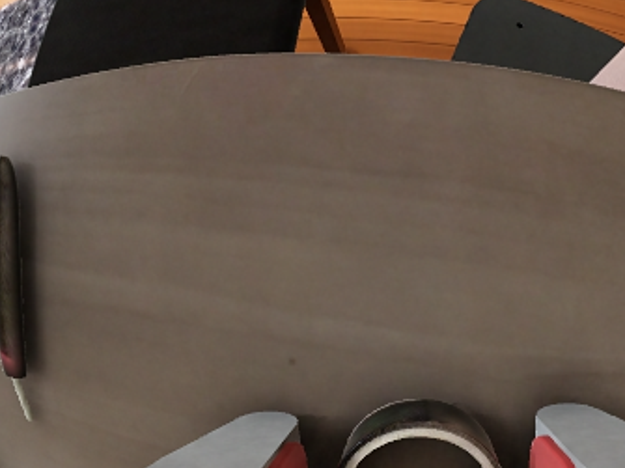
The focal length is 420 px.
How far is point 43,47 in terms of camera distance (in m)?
0.555

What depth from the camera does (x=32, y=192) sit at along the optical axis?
154mm

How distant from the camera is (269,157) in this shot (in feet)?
0.416

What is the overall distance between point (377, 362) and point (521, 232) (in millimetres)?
55

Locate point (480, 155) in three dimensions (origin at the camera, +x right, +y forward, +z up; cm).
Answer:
(4.6, 11.2, 2.3)

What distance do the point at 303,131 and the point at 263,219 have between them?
0.028 m

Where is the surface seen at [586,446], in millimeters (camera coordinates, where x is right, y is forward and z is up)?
(59, 71, -47)

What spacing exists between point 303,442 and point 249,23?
0.466 m

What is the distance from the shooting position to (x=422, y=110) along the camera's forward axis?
11.7cm

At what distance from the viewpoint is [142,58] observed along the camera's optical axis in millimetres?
494

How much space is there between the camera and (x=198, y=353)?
5.09 inches

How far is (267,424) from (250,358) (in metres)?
0.022

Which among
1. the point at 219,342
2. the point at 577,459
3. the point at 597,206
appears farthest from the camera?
the point at 219,342

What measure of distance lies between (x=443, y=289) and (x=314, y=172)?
5.0cm

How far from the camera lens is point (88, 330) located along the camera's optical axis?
14.2cm

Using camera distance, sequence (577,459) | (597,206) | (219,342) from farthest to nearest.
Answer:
(219,342)
(597,206)
(577,459)

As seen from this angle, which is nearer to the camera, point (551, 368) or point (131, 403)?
point (551, 368)

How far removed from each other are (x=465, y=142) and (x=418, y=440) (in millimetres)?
88

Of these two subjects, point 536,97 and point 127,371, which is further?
point 127,371

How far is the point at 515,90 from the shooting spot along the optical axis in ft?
0.361

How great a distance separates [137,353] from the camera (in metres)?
0.135

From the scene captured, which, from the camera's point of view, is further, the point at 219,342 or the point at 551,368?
the point at 219,342

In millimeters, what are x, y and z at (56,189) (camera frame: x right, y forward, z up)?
(-103, 149, 20)
